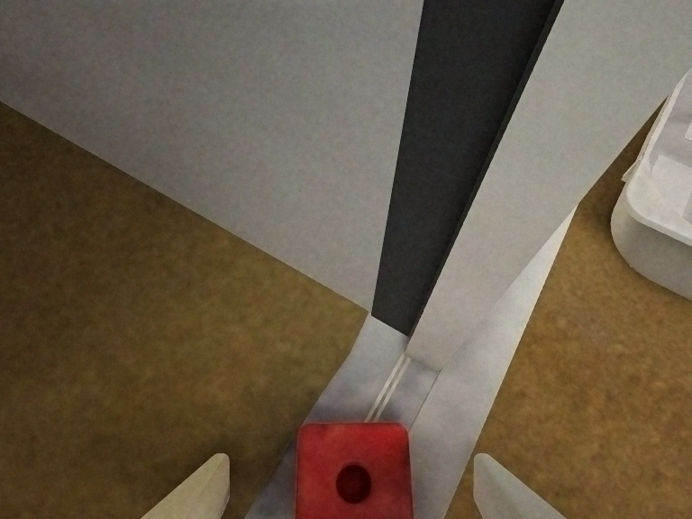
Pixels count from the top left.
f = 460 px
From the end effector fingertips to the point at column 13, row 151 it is two hundred twenty-five millimetres.
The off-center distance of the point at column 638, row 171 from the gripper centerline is two hundred forty-six millimetres right.
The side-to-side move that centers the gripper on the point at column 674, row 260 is two hundred ninety-one millimetres right.
